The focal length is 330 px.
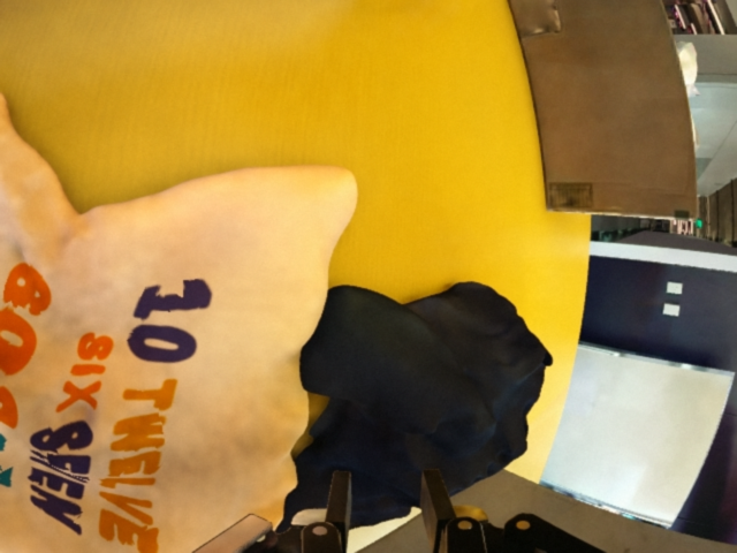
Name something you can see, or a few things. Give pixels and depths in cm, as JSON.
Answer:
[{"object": "brown cardboard box", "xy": [627, 114], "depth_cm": 33.4}]

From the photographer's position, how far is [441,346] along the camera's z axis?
209 mm

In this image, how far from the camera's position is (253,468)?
0.179 metres

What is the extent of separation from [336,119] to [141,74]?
0.462 feet

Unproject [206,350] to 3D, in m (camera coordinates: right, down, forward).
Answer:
(-0.083, 0.038, 0.151)

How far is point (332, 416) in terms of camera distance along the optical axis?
0.236m

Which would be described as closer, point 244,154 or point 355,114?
point 244,154

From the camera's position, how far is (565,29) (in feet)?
1.131

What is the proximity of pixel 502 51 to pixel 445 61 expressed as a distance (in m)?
0.177

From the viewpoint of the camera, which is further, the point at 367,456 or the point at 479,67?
the point at 479,67

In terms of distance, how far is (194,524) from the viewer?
14.0 centimetres

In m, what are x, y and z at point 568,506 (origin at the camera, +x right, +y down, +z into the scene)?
(0.302, 0.347, 0.341)

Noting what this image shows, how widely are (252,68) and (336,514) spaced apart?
24.2cm

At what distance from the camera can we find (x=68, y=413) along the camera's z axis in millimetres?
108

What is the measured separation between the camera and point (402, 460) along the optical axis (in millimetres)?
185

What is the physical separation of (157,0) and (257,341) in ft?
0.735

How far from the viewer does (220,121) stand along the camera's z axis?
0.168 metres

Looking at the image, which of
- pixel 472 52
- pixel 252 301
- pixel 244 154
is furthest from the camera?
pixel 472 52
